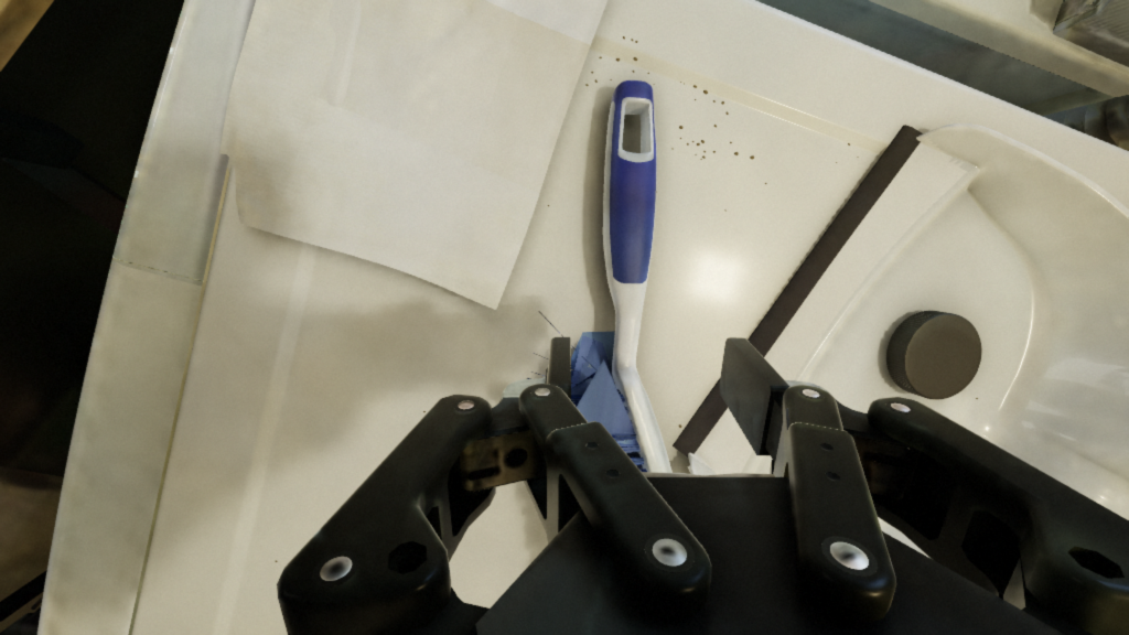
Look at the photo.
Depth comparison of the black round cap and the paper towel: the farther is the black round cap.
Measured across, the black round cap comes to 52 mm.
